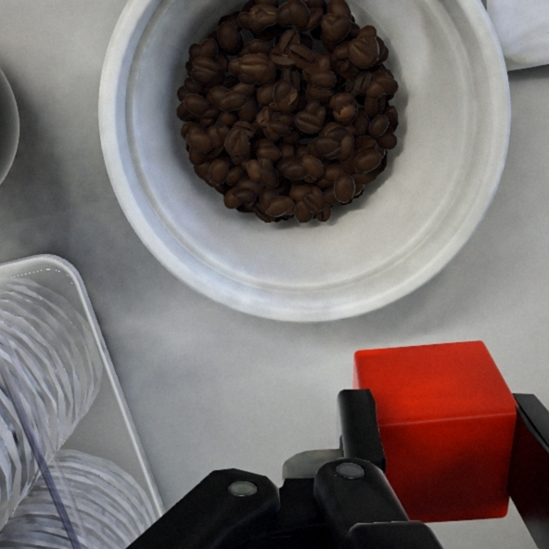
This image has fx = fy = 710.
How far does the clear plastic cup holder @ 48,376 sit to either side of the jaws, in cm? Answer in JSON. Count right as positive. -> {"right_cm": -13.3}
How far does the coffee beans @ 328,62 sit to either side of the jaws, in cm? Answer in JSON. Use signs: + is right. -> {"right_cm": -2.0}
In the gripper's frame of reference, is the coffee beans @ 328,62 up or down from the jaws' axis, and how much, in cm? Answer in JSON. Positive means up. -> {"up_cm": 9.2}
What's the approach distance from the fingertips to the clear plastic cup holder, in cm? Answer in JSON. -> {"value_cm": 11.2}
how far forward along the tool axis is the coffee beans @ 328,62 relative to the finger tips
I need it in cm. Answer in JSON. -> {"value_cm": 14.3}
